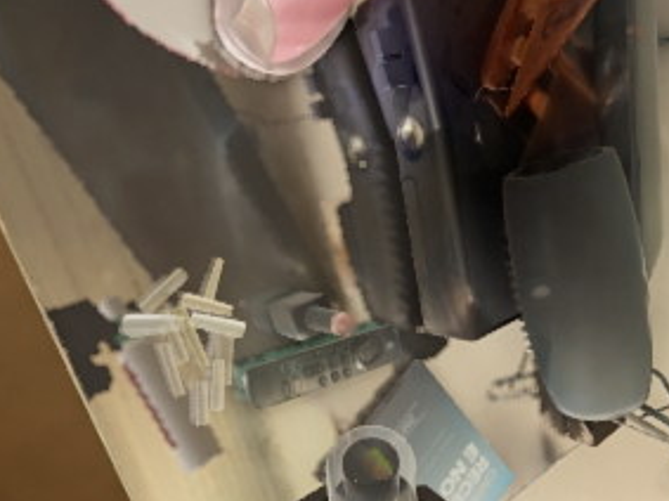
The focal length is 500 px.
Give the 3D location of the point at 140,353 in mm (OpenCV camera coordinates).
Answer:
(-130, 77, 356)

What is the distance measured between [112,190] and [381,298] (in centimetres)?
22.7

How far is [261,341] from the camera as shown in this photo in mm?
398

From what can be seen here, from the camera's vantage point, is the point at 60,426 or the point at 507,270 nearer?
the point at 507,270

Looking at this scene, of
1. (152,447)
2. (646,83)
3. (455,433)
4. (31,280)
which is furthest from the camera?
(455,433)

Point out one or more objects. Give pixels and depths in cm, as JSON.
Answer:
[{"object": "orange wooden sailing boat", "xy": [521, 5], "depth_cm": 40.4}, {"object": "remote control", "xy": [343, 365], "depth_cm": 41.0}, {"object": "barrel speaker", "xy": [566, 275], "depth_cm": 34.6}]

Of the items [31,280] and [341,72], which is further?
[341,72]

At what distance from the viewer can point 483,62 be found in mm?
409

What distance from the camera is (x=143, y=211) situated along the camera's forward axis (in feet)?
1.189

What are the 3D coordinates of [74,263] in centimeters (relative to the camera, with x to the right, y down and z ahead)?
(-16.0, 1.5, 34.2)

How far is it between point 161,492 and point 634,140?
0.458 m

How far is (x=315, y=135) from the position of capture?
0.426m

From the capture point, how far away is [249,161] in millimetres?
399

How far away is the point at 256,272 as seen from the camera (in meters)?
0.398

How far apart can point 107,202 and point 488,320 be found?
298 mm

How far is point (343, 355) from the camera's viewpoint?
1.345 feet

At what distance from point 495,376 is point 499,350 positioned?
1.18 inches

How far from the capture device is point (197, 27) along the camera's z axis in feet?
1.264
